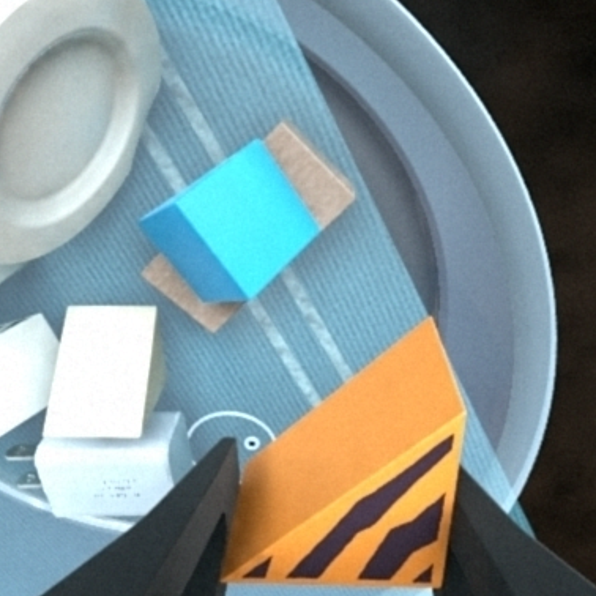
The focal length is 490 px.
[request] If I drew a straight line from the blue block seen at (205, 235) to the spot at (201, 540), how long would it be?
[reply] 6.2 centimetres
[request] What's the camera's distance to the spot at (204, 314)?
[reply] 14.4 centimetres
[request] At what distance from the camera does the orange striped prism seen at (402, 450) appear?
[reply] 7.7 centimetres
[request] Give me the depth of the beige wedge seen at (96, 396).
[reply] 15.1 centimetres
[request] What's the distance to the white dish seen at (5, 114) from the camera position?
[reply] 9.3 centimetres
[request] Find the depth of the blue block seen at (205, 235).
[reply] 11.2 centimetres
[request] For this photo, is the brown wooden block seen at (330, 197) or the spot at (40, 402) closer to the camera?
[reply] The brown wooden block seen at (330, 197)
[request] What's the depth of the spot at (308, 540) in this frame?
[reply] 8.6 centimetres
